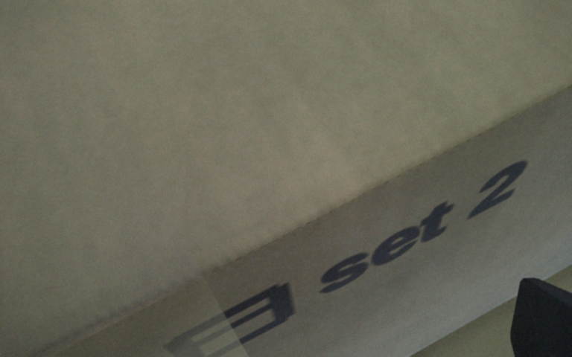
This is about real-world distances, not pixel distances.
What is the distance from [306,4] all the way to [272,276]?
0.04 m

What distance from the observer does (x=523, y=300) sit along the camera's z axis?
11.5cm

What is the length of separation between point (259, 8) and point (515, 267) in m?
0.12

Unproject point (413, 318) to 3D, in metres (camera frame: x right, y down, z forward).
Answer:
(0.034, 0.037, 0.169)

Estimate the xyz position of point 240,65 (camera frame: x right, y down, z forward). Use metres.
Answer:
(-0.007, -0.016, 0.093)

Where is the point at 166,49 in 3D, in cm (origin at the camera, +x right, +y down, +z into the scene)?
(-1.8, -1.9, 9.5)

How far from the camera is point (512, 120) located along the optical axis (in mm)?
88

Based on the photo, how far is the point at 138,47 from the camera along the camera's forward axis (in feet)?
0.31

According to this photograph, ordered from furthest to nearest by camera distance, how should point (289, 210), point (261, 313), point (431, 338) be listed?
point (431, 338), point (261, 313), point (289, 210)

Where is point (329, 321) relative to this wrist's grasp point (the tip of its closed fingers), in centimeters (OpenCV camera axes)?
(1.1, 0.5, 0.9)

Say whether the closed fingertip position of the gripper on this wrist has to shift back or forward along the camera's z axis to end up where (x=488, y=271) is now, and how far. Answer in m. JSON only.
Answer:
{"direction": "forward", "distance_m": 0.044}

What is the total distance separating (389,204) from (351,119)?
0.045 ft

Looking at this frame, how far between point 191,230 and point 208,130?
15mm

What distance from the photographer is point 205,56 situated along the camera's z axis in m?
0.09

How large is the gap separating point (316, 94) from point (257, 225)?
0.83 inches

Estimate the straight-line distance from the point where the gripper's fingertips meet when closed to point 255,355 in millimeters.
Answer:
11

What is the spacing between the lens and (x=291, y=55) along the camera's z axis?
0.09 metres

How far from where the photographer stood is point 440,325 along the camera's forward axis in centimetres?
20.1

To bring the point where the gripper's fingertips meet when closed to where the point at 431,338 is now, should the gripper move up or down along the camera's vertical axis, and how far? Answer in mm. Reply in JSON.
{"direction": "down", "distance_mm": 30}

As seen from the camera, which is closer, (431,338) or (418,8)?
(418,8)

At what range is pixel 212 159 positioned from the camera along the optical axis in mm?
86

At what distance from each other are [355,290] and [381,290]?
0.036 feet

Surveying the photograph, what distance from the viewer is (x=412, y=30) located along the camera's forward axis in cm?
9.3

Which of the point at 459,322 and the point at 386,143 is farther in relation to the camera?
the point at 459,322

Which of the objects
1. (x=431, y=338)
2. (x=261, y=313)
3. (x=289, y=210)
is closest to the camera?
(x=289, y=210)

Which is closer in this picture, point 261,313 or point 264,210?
point 264,210

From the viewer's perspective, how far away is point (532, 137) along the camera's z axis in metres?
0.10
